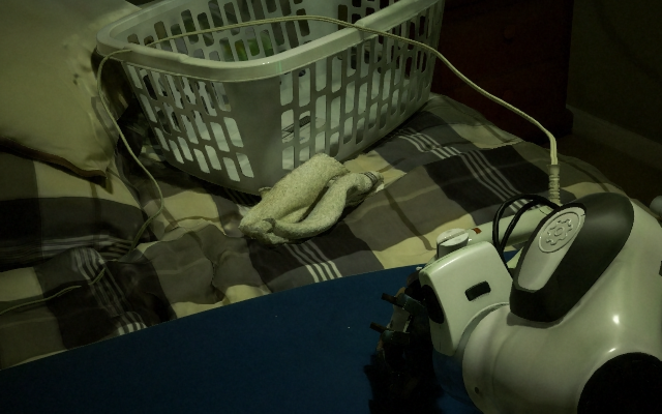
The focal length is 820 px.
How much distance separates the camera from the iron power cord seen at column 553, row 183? 86.2 cm
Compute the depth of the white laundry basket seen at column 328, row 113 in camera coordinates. 127.5 cm
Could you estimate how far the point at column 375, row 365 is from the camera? 85.2 cm
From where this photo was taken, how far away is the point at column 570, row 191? 118.2 cm
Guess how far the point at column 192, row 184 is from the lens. 128.7 cm
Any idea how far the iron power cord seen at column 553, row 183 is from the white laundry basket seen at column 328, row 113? 49.2 cm
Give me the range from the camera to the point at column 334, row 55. 122.4 cm
